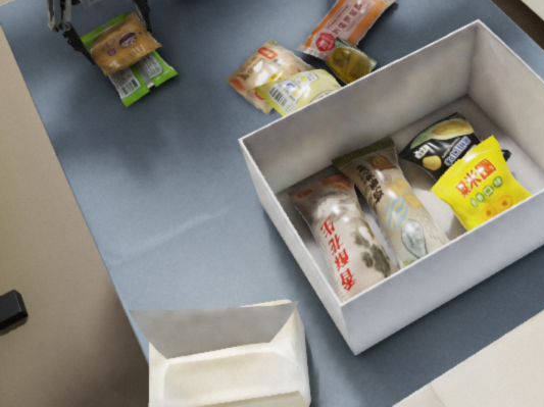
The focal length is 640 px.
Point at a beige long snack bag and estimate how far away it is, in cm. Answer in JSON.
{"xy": [404, 208], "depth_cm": 68.1}
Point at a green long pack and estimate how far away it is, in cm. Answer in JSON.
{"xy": [147, 66], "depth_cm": 84.6}
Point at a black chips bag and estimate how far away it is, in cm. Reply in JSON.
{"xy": [432, 145], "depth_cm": 70.7}
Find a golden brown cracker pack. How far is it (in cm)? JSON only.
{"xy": [126, 51], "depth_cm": 84.0}
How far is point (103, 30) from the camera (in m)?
0.902
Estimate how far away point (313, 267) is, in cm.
57.0
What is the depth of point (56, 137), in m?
0.820
